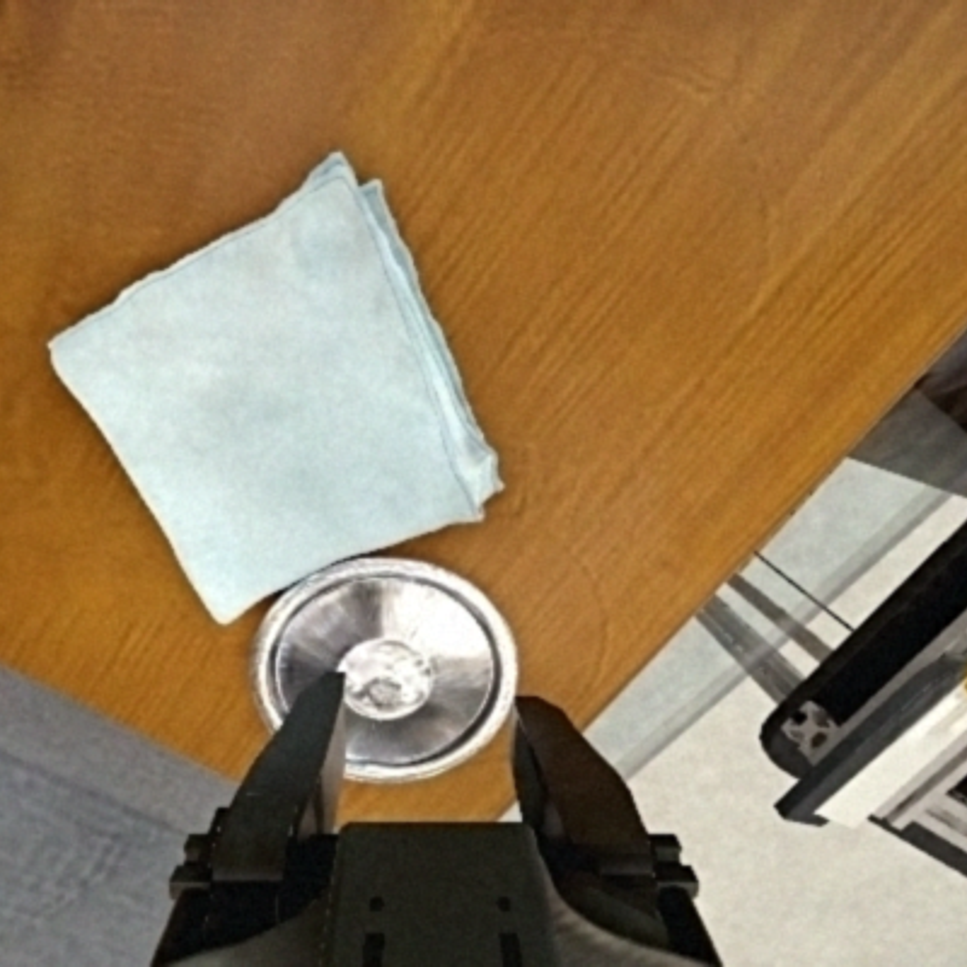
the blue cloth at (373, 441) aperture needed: 10 centimeters.
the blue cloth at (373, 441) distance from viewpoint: 17 centimeters.
